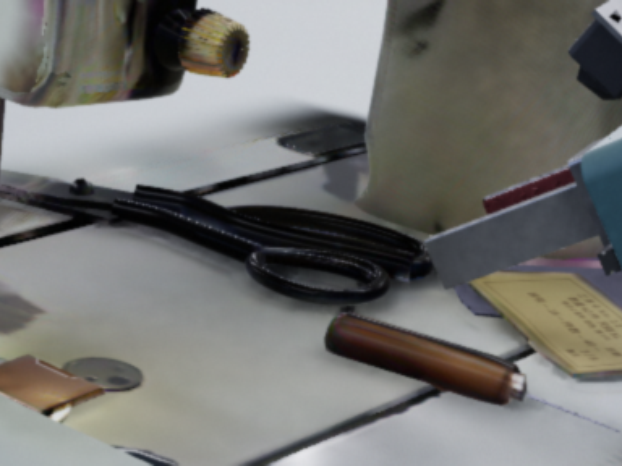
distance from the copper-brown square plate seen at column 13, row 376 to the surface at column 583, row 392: 195 millimeters
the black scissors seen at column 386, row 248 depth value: 816 millimeters
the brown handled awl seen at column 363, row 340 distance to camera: 733 millimeters
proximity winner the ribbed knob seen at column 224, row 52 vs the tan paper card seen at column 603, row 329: The ribbed knob
